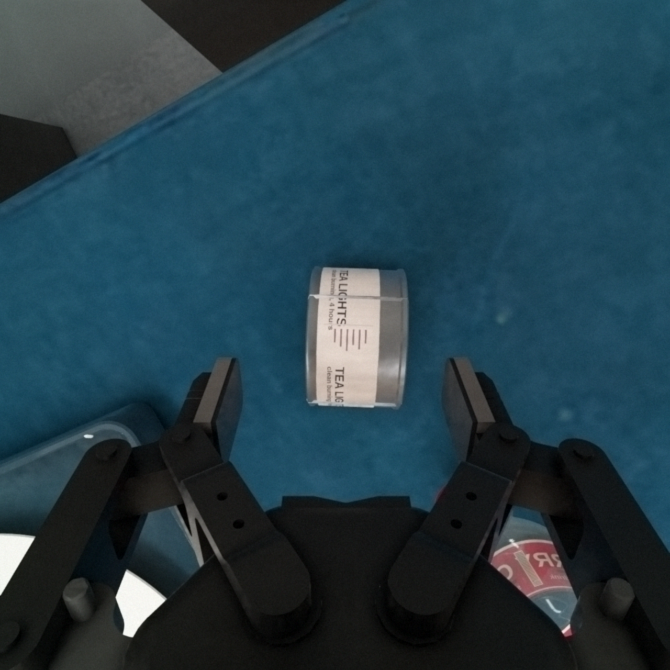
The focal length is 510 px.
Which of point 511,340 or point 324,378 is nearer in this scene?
point 324,378

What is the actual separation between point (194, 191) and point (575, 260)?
17.5 centimetres

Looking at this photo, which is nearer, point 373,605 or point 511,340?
point 373,605

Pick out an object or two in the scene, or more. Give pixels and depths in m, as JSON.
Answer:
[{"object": "grey can", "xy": [390, 279], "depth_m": 0.196}]

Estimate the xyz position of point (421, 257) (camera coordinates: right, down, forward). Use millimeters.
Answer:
(40, -35, 232)

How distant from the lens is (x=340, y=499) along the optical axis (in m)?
0.268

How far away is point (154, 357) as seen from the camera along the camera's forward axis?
0.823 feet

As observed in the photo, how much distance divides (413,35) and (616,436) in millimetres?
210

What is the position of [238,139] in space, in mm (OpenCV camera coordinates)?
(-42, -86, 222)

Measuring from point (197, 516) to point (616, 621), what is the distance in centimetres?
9.1

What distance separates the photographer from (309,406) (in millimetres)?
255

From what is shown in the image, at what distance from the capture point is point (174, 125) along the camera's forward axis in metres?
0.221

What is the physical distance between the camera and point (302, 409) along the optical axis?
255 mm

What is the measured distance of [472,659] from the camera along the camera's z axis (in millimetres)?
90

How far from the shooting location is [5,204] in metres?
0.234

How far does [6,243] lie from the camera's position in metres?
0.238

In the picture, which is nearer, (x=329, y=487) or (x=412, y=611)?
(x=412, y=611)

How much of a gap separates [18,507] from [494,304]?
0.890 ft
